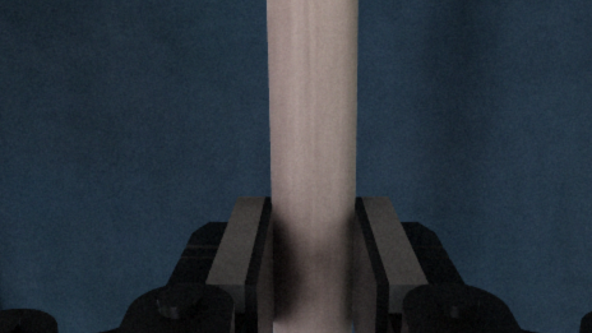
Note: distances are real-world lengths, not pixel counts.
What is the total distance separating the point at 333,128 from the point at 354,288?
0.099ft

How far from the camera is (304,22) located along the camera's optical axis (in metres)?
0.09

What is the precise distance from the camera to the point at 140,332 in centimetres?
6.2

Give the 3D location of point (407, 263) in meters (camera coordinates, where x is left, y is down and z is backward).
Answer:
(-0.015, 0.013, -0.079)

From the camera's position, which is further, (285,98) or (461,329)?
(285,98)

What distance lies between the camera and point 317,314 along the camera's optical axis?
101 mm

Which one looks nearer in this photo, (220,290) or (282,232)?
(220,290)

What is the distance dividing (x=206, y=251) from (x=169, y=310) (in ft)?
0.09

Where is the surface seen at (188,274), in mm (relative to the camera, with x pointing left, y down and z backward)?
(16, 16, -85)

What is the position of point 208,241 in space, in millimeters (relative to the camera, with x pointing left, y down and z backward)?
(14, 12, -97)

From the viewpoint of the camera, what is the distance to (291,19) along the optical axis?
0.09 m

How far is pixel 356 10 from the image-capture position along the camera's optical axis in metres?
0.09

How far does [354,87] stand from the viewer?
9.4 cm

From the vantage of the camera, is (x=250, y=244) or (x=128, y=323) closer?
(x=128, y=323)

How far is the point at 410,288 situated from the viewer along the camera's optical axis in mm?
74

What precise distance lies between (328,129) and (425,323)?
0.04 metres

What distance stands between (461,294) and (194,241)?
4.7 cm

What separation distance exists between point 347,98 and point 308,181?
15mm

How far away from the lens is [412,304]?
6.7 centimetres

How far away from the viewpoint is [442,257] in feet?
0.30
